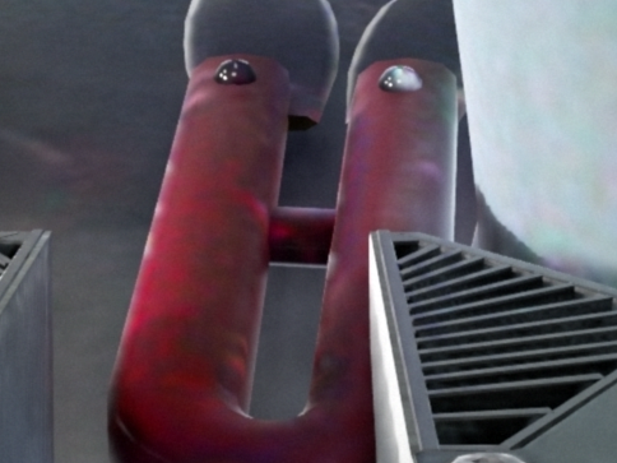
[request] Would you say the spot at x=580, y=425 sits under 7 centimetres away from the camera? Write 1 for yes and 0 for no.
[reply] 0
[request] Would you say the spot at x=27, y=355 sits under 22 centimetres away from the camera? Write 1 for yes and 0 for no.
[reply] 1
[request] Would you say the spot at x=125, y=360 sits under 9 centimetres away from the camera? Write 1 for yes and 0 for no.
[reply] 0
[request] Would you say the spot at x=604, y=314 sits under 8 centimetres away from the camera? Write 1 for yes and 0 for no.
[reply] 0
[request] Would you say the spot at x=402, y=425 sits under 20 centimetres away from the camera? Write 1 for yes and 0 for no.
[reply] 1
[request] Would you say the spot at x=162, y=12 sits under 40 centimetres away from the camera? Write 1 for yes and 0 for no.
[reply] 1
